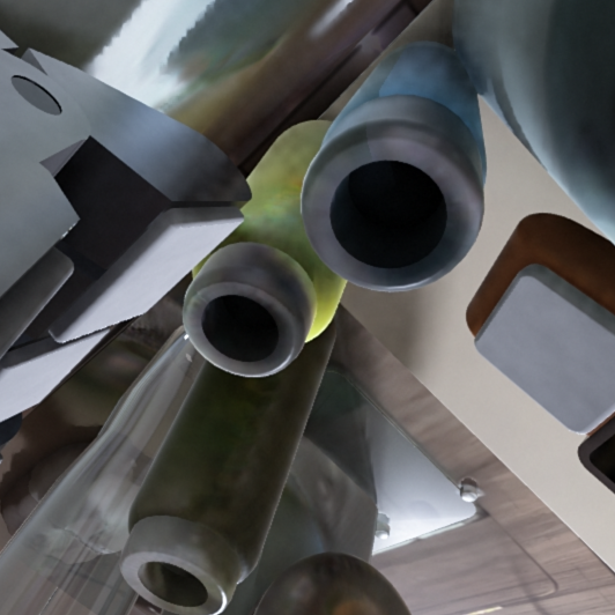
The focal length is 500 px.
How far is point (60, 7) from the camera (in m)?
0.069
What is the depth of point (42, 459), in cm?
50.4
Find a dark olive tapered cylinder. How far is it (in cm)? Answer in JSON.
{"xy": [213, 497], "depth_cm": 18.8}
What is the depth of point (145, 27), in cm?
9.8
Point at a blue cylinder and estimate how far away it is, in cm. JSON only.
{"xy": [379, 152], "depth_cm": 8.5}
